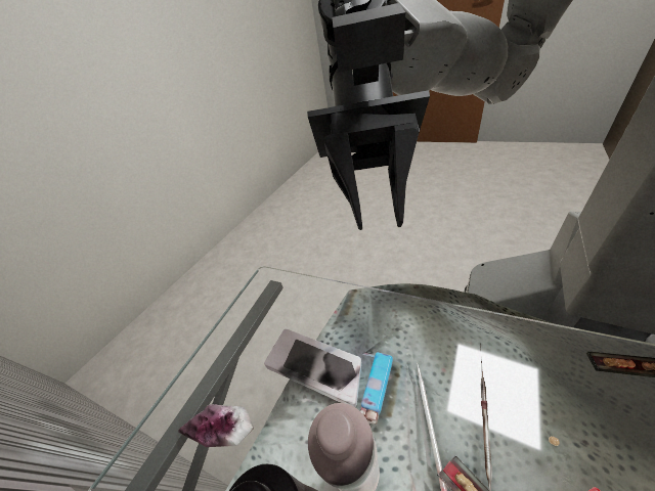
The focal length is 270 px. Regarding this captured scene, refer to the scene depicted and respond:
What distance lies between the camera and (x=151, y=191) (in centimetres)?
151.9

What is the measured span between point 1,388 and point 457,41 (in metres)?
1.12

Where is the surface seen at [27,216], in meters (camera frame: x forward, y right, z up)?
(1.108, -1.223, 0.119)

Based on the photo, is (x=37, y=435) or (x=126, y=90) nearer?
(x=37, y=435)

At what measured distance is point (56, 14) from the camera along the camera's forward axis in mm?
1076

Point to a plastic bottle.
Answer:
(340,437)

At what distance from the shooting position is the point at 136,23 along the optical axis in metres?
1.31

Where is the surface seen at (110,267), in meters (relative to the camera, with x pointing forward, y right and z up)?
(1.406, -1.124, -0.114)

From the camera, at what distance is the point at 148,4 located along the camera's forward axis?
134.1 centimetres

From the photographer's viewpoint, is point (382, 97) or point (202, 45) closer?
point (382, 97)

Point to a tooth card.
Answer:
(601, 362)

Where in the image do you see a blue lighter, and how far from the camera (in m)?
(381, 362), 0.336 m

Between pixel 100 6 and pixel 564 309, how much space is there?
2012 millimetres

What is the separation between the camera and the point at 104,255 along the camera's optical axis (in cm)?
137.5

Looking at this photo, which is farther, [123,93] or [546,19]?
[123,93]

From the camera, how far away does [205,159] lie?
177.3 centimetres

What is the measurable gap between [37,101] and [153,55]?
578 mm

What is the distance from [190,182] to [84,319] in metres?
0.92

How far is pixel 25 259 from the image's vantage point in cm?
112.6

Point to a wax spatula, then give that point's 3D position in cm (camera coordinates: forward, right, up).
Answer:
[440, 466], at (26.0, 10.8, -21.1)

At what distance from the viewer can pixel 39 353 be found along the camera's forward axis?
1.22 m
